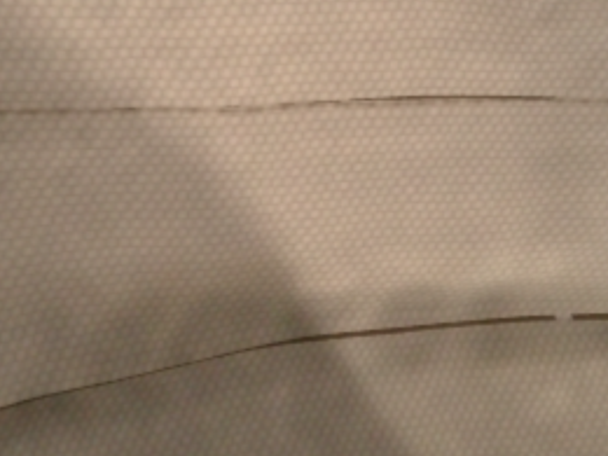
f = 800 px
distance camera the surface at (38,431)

The estimated depth of the surface at (38,431) from the camera is 0.085 meters.

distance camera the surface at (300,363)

The estimated depth of the surface at (300,363) from the camera is 0.098 meters.

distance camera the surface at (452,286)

The estimated depth of the surface at (452,286) from the camera is 0.100 meters.

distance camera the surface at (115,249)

The estimated depth of the surface at (115,249) from the camera is 0.083 meters.

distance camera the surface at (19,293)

The estimated depth of the surface at (19,293) from the camera is 0.081 meters.

